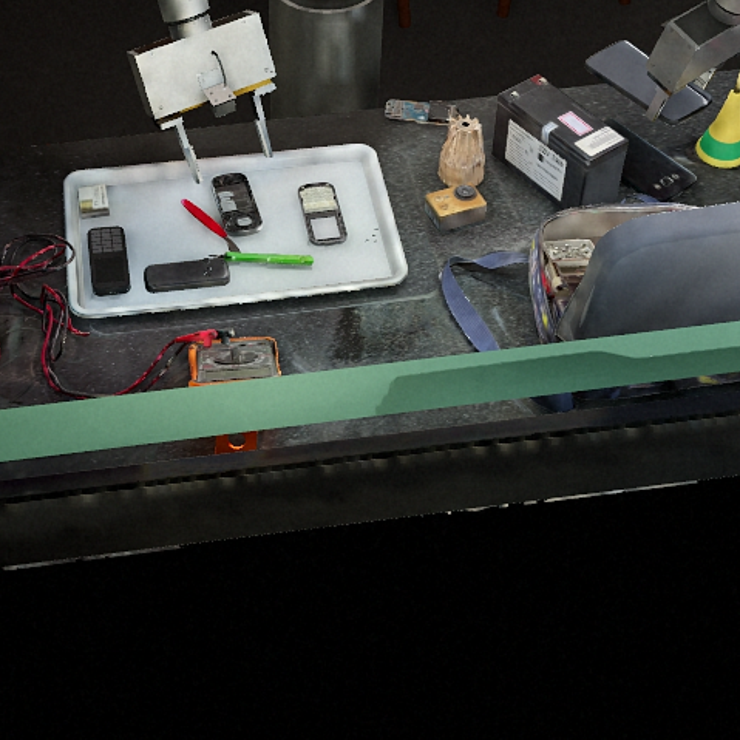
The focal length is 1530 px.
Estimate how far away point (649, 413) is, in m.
1.49
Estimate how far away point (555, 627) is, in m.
1.74
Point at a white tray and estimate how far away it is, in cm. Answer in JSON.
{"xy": [173, 237], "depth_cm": 180.1}
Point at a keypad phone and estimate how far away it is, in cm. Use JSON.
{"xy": [108, 238], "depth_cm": 178.5}
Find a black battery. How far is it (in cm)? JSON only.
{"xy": [577, 173], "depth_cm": 175.7}
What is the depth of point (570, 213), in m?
1.70
